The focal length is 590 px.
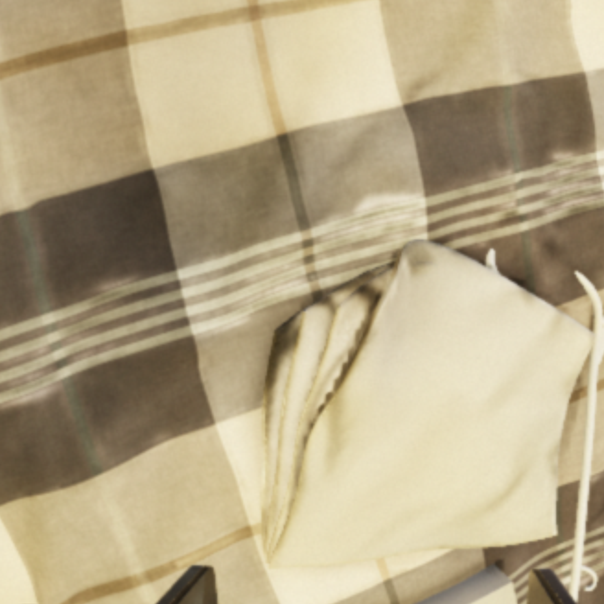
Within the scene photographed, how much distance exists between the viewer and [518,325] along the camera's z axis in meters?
0.351

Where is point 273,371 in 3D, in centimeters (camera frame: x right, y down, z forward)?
(-1.7, 3.9, 33.8)

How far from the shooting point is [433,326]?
346mm

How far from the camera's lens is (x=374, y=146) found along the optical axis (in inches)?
13.62

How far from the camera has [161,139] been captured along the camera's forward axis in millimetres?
329

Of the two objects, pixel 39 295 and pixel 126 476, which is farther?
pixel 126 476

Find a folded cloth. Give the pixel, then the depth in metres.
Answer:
(431,431), 0.350 metres

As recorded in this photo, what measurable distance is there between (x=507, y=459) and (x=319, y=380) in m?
0.144

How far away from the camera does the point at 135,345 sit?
32.9cm

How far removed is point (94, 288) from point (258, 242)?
9.6 cm

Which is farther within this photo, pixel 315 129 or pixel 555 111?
pixel 555 111

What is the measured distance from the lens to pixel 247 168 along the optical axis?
0.344m

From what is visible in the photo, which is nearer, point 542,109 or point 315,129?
point 315,129

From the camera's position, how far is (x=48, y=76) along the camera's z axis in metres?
0.299

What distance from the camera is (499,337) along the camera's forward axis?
350 mm

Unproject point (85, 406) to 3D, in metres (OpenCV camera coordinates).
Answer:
(-0.126, 0.058, 0.325)

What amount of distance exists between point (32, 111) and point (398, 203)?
0.220 meters

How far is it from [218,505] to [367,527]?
0.311 feet
